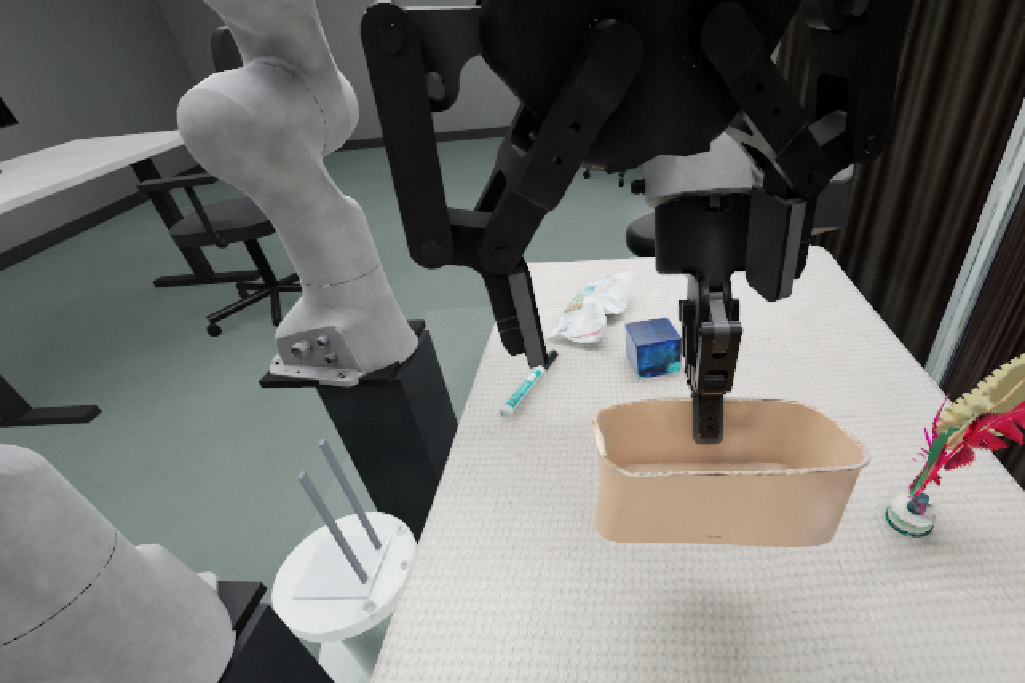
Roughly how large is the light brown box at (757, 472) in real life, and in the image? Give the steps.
Actual size: about 14.8 cm
Edges: (599, 472), (858, 472)
Size in the image = 858 - 599 = 259 px
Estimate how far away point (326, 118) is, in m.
0.627
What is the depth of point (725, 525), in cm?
31.8
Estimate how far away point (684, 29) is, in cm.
12.8
